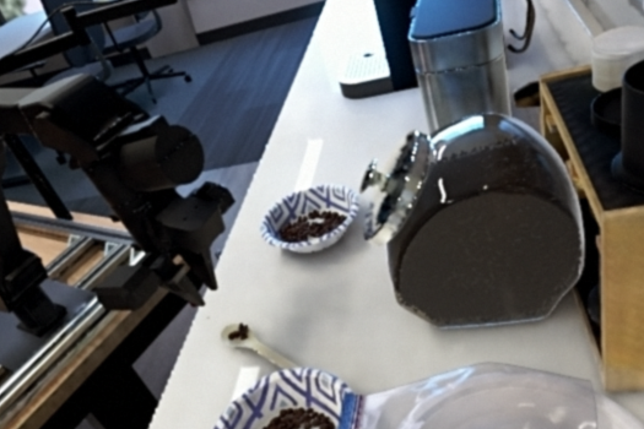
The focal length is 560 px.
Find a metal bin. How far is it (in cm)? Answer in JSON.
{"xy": [445, 55], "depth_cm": 75.8}
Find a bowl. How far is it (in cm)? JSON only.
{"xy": [312, 386], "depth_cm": 58.2}
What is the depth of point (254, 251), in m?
0.851
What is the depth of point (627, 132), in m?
0.417
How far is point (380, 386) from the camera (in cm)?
59.1
